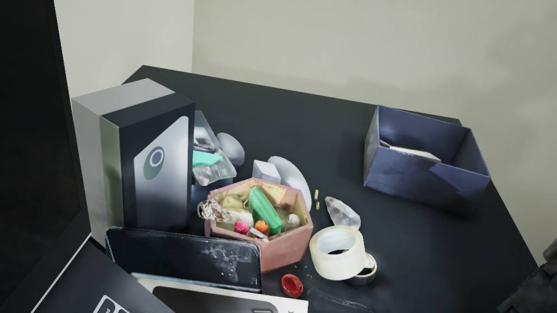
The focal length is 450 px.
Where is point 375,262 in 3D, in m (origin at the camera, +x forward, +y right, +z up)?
(0.509, 0.110, -0.120)

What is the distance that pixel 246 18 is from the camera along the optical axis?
4.164 ft

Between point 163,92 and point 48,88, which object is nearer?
point 48,88

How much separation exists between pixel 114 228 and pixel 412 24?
1046 mm

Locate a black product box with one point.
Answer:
[147,156]

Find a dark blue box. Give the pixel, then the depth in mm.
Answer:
(403, 181), 632 mm

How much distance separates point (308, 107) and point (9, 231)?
714 millimetres

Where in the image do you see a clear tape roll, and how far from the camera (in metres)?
(354, 240), 0.501 metres

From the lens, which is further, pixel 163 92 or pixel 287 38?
pixel 287 38

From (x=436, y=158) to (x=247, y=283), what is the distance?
0.325m

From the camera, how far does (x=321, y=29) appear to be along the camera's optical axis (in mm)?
1261

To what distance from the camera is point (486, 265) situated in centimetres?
55.0

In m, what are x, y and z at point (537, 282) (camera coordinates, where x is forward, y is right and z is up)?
(0.313, 0.180, -0.088)

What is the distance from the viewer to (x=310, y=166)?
0.691m

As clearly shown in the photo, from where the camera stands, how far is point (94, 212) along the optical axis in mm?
473

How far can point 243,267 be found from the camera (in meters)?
0.438

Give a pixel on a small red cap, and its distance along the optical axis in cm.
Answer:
(288, 286), 47.5 cm

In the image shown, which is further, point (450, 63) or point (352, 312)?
point (450, 63)

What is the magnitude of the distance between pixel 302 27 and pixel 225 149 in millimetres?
738

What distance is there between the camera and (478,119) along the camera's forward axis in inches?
53.01

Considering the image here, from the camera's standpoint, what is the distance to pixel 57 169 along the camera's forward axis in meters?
0.223

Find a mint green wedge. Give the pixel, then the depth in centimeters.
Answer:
(210, 157), 56.2 centimeters
